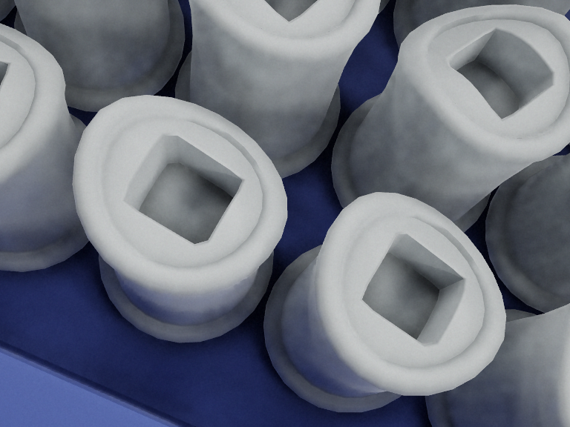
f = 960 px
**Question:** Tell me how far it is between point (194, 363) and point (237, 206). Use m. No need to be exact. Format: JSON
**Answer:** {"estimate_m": 0.12}

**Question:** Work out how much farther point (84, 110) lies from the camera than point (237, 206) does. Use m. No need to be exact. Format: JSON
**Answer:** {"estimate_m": 0.12}

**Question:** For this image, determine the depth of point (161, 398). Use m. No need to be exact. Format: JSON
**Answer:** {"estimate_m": 0.36}

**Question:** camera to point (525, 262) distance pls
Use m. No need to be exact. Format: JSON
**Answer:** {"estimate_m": 0.36}

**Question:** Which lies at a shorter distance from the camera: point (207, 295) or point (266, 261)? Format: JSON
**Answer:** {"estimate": "point (207, 295)"}

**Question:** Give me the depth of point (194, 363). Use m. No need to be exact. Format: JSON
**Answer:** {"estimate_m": 0.36}

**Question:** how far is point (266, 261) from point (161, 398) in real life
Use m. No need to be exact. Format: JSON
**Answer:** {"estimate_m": 0.06}

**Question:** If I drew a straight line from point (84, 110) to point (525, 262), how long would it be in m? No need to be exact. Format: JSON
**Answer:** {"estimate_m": 0.18}

